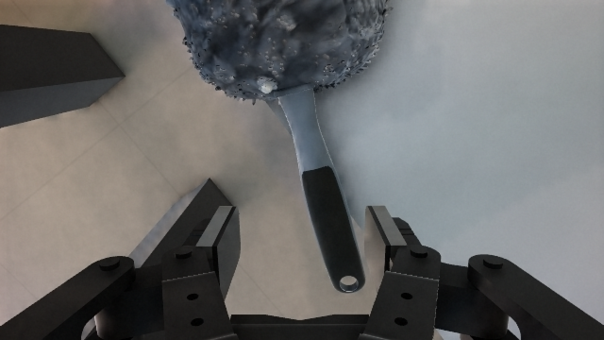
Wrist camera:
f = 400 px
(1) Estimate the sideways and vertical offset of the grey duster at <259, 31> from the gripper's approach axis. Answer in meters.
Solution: Move 0.021m left and 0.077m up.
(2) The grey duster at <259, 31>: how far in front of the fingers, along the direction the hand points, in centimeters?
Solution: Around 6.0cm forward.
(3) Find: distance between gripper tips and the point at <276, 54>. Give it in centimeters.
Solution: It measures 9.4cm.
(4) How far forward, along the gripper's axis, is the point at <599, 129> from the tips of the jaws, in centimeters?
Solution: Approx. 11.0cm.
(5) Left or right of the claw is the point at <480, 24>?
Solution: It's right for the point at <480, 24>.
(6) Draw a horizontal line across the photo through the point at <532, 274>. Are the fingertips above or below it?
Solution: In the photo, the fingertips are above the point at <532, 274>.
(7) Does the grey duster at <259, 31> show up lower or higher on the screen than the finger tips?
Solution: In the camera image, the grey duster at <259, 31> appears higher than the finger tips.
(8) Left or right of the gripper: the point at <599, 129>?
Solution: From what I can see, right.
